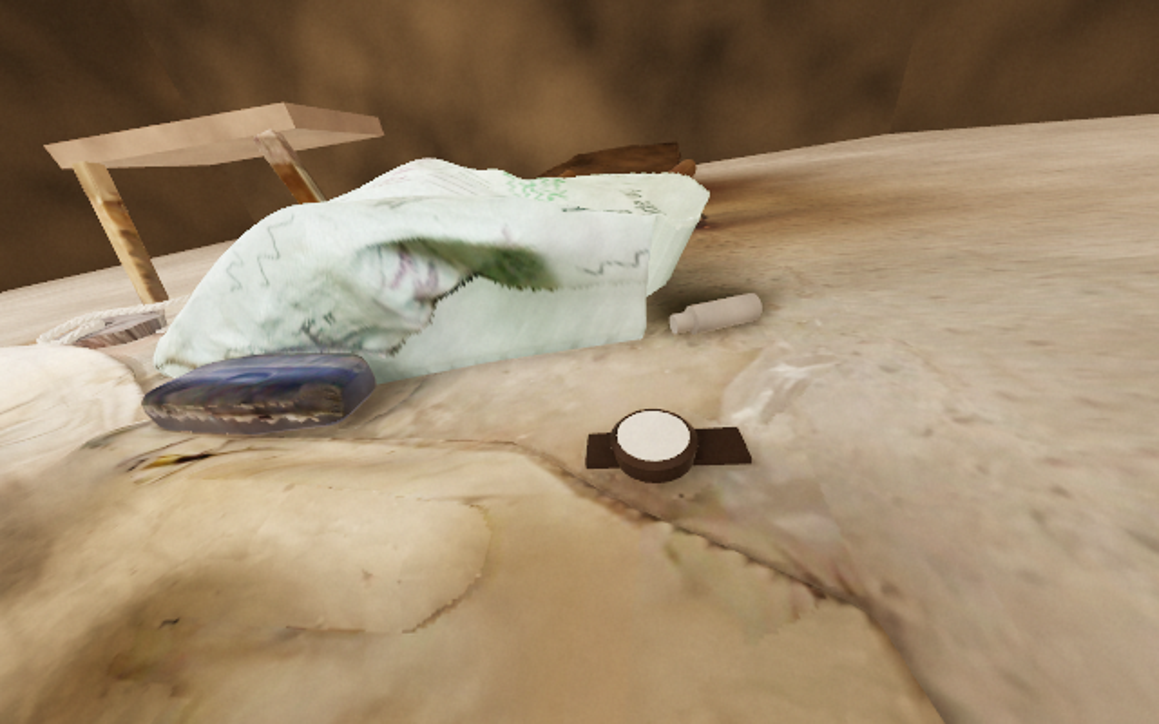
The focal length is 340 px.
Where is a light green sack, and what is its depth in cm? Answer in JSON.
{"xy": [473, 234], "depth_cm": 26.4}
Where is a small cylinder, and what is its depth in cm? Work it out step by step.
Pixel: (741, 312)
Edge pixels: (670, 324), (762, 305)
Size in the image = √((762 - 670)² + (324 - 305)²) = 94 px
Actual size ≈ 7.4 cm
Distance from the camera = focal length × actual size / size in the image = 340 × 7.4 / 94 = 26.8 cm
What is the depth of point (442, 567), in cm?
12.7
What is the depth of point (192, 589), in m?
0.13
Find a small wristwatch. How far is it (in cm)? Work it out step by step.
Pixel: (661, 460)
Edge pixels: (586, 446), (745, 446)
Size in the image = 745 - 586 = 159 px
Actual size ≈ 8.0 cm
Distance from the camera = focal length × actual size / size in the image = 340 × 8.0 / 159 = 17.1 cm
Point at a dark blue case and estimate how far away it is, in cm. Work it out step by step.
Pixel: (254, 388)
Edge pixels: (147, 393), (371, 393)
Size in the image = 371 - 147 = 224 px
Actual size ≈ 15.5 cm
Distance from the camera = focal length × actual size / size in the image = 340 × 15.5 / 224 = 23.5 cm
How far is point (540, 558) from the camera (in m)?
0.13
